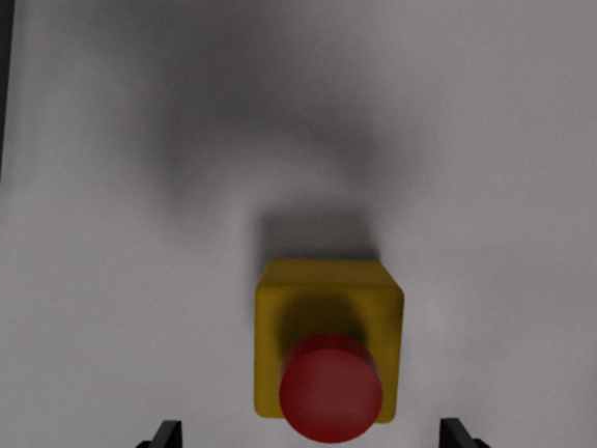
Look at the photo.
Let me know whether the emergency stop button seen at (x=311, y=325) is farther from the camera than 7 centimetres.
Yes.
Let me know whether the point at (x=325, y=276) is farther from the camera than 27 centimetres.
No.
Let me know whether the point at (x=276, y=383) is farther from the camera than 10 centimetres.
Yes.
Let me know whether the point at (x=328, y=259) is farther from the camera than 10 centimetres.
Yes.
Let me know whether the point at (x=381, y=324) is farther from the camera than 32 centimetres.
No.
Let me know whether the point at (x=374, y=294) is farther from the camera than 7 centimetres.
Yes.
